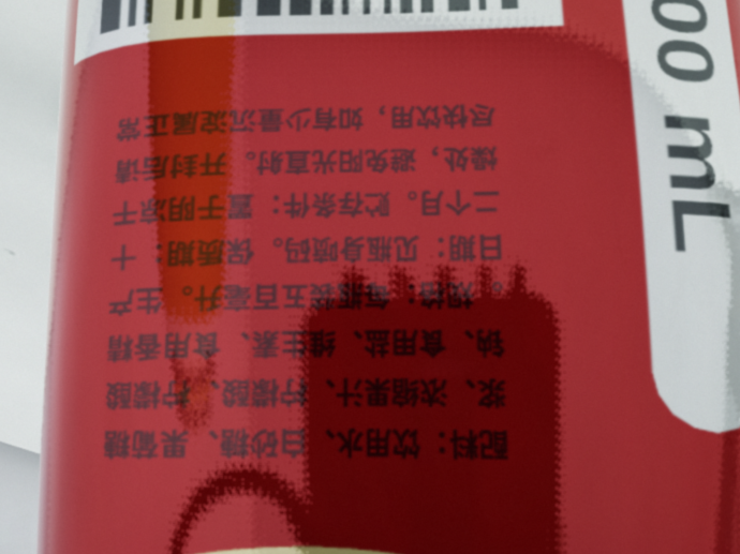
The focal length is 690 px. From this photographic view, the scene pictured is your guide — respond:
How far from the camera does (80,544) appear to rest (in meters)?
0.049

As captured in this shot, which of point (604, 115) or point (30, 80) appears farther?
point (30, 80)

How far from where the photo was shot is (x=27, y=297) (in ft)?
1.116

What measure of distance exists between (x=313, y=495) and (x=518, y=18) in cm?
3.8

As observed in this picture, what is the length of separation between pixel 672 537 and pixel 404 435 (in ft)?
0.060

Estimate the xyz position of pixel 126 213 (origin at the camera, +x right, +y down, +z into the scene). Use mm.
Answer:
(-18, -5, 51)

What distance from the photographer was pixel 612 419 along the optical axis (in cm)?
4.6

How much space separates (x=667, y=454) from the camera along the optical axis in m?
0.045

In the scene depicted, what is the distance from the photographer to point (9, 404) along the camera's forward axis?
487mm

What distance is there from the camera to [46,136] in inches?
9.25

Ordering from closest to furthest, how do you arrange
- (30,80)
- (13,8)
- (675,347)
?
(675,347), (13,8), (30,80)

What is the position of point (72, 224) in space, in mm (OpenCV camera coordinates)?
(-23, -4, 54)

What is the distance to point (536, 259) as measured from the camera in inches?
1.88

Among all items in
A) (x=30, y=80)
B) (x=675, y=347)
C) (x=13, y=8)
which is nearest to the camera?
(x=675, y=347)

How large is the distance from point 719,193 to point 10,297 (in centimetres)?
35.9

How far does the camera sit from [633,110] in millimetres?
50

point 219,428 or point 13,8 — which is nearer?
point 219,428

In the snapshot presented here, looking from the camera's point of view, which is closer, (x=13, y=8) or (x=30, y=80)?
(x=13, y=8)

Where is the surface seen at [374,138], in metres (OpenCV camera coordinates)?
(0.000, -0.010, 0.051)

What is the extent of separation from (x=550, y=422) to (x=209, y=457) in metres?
0.023

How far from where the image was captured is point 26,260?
0.310 m

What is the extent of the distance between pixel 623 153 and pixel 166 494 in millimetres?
40
